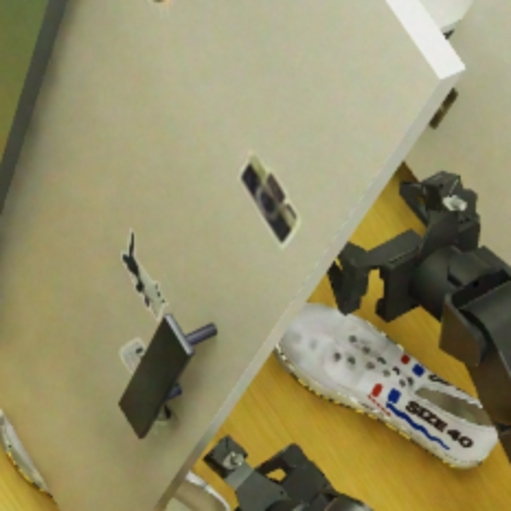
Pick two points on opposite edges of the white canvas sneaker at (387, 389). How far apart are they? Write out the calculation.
True size ≈ 7.4 cm
Opposite edges: (371, 418), (409, 354)
Size in pixels = √((409 − 371)² + (418 − 354)²) = 74 px
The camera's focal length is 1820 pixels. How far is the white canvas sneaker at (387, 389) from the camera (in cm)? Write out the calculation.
Distance from the camera = focal length × true size ÷ size in pixels = 1820 × 7.4 ÷ 74 = 182.0 cm
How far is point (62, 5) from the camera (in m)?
1.14
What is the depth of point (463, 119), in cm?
169.8
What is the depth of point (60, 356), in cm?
142.2
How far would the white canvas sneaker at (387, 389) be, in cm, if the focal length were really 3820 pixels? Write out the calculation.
Distance from the camera = focal length × true size ÷ size in pixels = 3820 × 7.4 ÷ 74 = 382.0 cm
